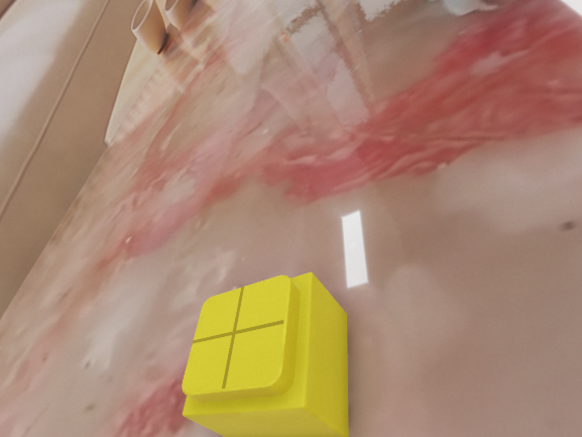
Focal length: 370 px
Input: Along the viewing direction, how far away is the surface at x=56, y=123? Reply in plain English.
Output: Maybe 39.8 centimeters.
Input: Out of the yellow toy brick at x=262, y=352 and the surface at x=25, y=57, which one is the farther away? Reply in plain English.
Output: The surface at x=25, y=57 is more distant.
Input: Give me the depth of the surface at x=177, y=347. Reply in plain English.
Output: 12.1 centimeters from the camera.
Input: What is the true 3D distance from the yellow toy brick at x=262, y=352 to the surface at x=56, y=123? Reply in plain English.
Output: Around 43.8 centimeters, point to point.
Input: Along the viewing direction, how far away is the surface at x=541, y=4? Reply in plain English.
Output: The camera is 14.6 centimeters from the surface at x=541, y=4.
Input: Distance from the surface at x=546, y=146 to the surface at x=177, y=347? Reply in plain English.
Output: Around 11.9 centimeters.
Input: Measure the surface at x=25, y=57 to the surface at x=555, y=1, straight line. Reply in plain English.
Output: I'd say 44.7 centimeters.
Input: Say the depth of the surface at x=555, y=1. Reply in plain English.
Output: I'd estimate 14.3 centimeters.
